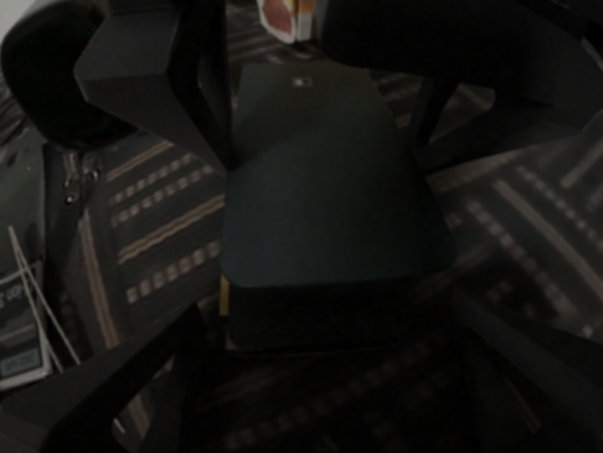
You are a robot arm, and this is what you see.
What's the depth of the dark green phone cover near <314, 129> in this frame? I need it in mm.

134 mm

What's the as-the-crow-flies distance from the dark green phone cover near <314, 129> to the spot at <84, 119>? I need it in mm.

130 mm

Less than 59 mm from the camera: is that where the spot at <411, 292> is? True or false?

false

More than 60 mm between the camera and the spot at <266, 186>? True or false?

true

Check if the spot at <84, 119> is closer to camera than the spot at <309, 225>. True or false?

false

I need to know if the spot at <348, 206> is closer than 54 mm to the camera. True or false?

false

Find the distance between the spot at <266, 186> and the spot at <411, 292>. I need it in mm.

66 mm

Report the depth value at the spot at <37, 37>. I need it in mm.

107 mm

